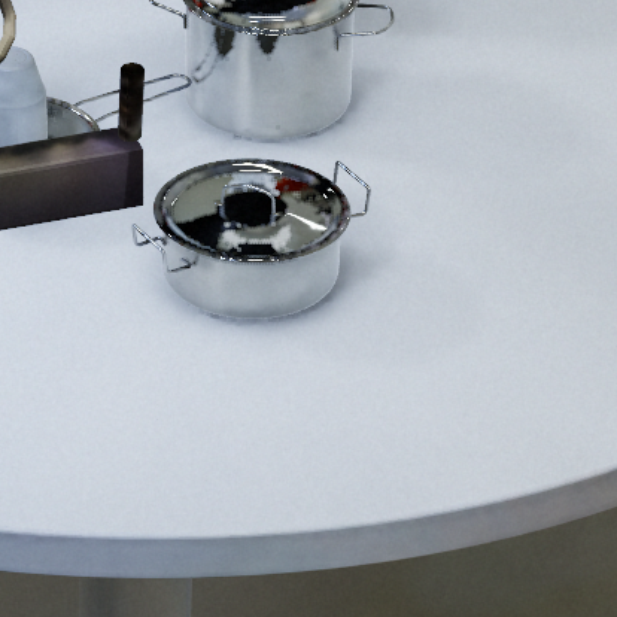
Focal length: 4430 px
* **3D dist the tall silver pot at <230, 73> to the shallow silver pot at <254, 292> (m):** 0.2
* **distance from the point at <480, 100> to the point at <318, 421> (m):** 0.3
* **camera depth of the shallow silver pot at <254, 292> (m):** 2.2
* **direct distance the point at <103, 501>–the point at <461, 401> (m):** 0.2
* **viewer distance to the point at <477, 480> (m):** 2.1
